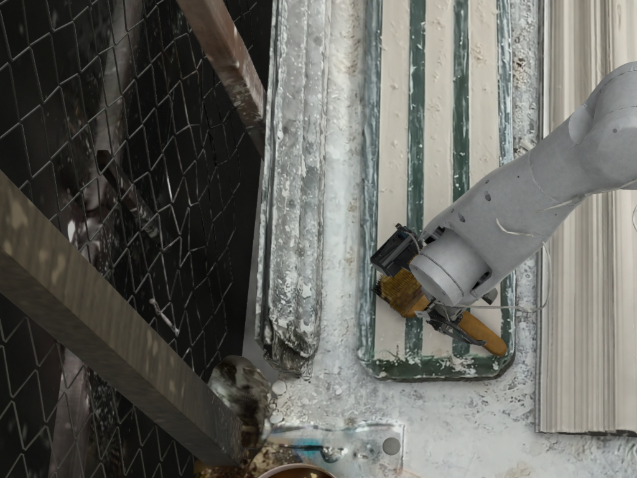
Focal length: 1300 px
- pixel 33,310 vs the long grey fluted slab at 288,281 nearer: pixel 33,310
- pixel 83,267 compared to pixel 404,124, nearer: pixel 83,267
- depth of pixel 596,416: 1.8 meters
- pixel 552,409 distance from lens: 1.8 meters
